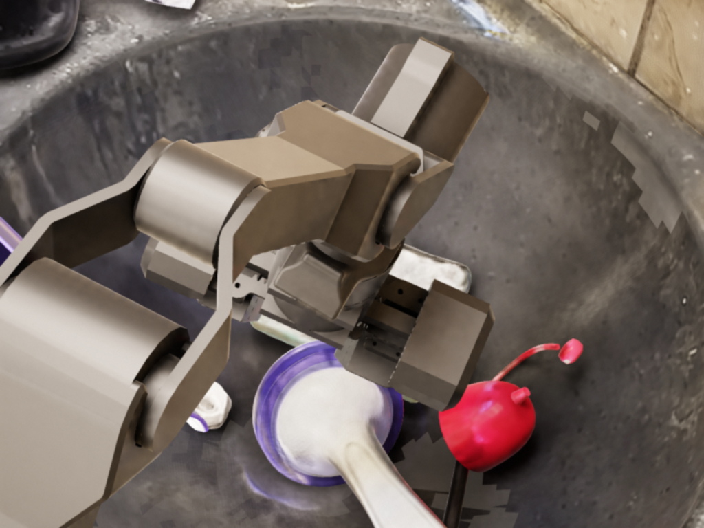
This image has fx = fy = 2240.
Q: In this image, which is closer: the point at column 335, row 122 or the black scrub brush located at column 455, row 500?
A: point at column 335, row 122
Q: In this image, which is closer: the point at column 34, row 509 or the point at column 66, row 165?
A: point at column 34, row 509
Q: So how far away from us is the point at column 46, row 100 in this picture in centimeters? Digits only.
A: 132
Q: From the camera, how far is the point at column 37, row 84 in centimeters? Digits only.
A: 133
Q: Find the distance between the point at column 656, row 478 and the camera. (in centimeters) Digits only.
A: 130
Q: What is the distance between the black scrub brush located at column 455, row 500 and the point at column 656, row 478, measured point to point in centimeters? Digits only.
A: 12
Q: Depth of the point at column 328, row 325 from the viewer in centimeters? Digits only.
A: 117
